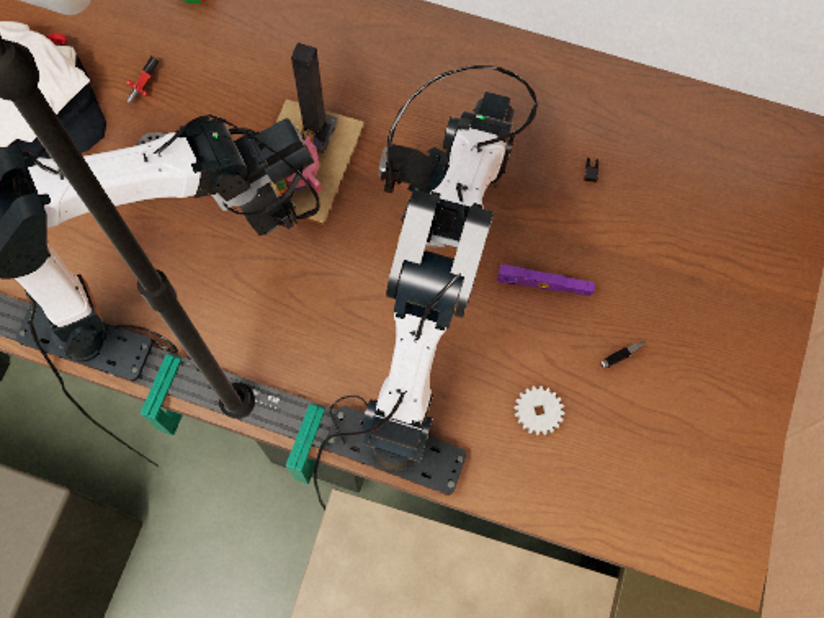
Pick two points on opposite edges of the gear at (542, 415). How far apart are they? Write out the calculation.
True span ≈ 7.0 cm
Edges: (528, 389), (550, 431)
Span in pixels = √((550 - 528)² + (431 - 389)²) = 47 px
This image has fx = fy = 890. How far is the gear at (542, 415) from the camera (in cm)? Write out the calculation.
Depth = focal length · true span / span in pixels = 890 · 7.0 / 47 = 132.6 cm
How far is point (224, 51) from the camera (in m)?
1.55
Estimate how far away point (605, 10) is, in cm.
143.6
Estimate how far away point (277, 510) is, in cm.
202.9
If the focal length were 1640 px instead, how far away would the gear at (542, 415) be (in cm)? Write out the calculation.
Depth = focal length · true span / span in pixels = 1640 · 7.0 / 47 = 244.3 cm
